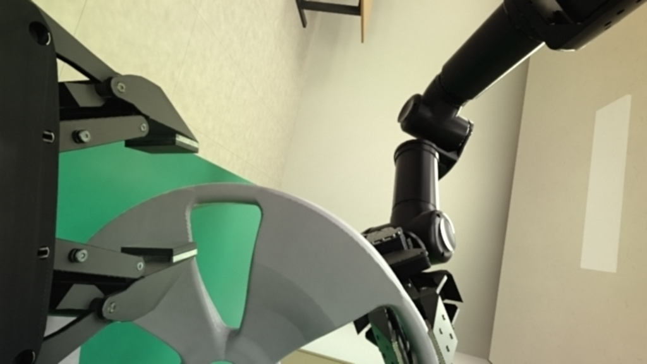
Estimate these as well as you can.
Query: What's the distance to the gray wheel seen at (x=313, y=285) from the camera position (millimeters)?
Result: From where the picture was taken, the gray wheel seen at (x=313, y=285) is about 206 millimeters away.
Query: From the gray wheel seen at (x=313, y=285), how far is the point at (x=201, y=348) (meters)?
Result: The 3D distance between the gray wheel seen at (x=313, y=285) and the point at (x=201, y=348) comes to 0.098 meters.
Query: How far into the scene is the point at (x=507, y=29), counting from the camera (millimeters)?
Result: Measured from the camera, the point at (x=507, y=29) is 451 millimeters away.
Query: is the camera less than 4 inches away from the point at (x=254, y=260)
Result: no
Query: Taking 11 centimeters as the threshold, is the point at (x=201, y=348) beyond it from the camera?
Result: yes
